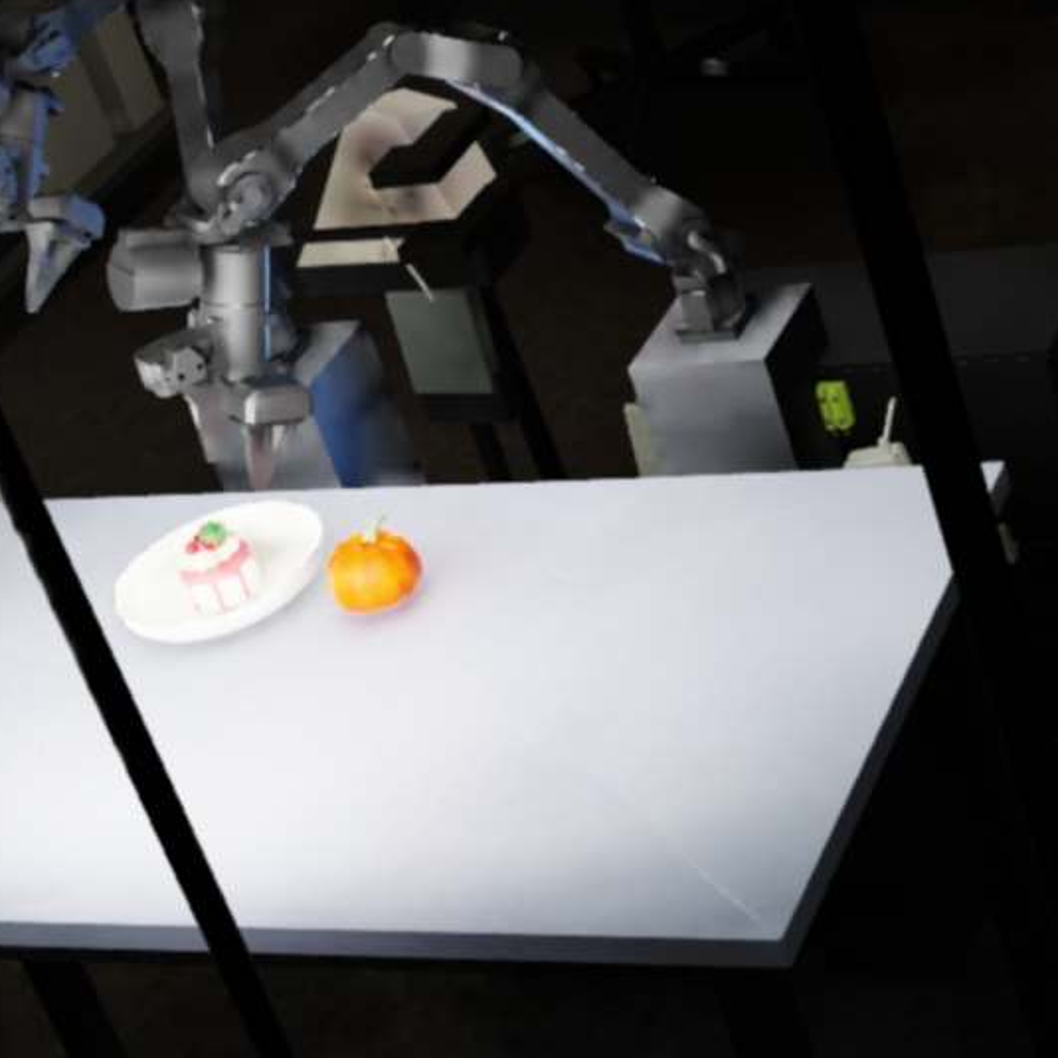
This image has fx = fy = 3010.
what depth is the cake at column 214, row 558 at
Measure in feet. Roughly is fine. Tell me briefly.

Around 9 feet.

